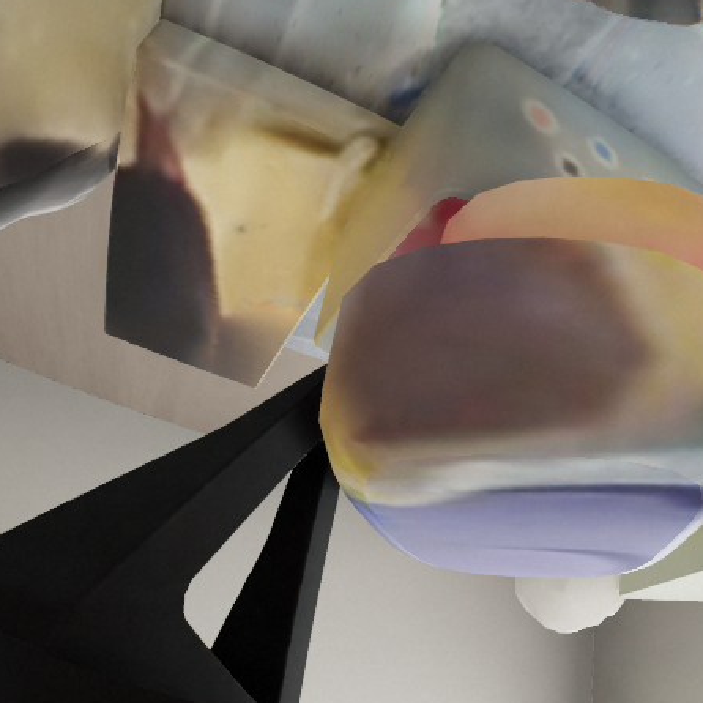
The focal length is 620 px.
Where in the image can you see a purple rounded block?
(645, 358)

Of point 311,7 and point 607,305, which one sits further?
point 311,7

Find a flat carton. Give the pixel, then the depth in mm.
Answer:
(281, 177), 230 mm

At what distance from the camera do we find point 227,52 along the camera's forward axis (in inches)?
7.95

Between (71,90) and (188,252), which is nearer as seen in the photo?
(71,90)

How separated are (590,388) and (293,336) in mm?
320

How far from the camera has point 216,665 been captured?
0.073 m

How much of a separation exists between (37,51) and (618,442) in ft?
0.635

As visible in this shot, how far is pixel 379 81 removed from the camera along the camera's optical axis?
0.679ft

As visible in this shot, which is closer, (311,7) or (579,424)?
(579,424)

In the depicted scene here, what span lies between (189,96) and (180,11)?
0.032 metres

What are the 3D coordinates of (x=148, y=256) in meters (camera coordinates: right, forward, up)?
(-0.102, 0.295, 0.045)

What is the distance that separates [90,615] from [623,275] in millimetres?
70

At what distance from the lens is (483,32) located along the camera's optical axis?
179 mm

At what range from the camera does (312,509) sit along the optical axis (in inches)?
4.17

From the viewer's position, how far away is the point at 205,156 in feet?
0.748

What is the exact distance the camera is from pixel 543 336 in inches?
2.66

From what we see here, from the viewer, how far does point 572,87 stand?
0.189 metres

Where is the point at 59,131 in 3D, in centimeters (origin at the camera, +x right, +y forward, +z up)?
(-10.6, 19.3, 7.3)
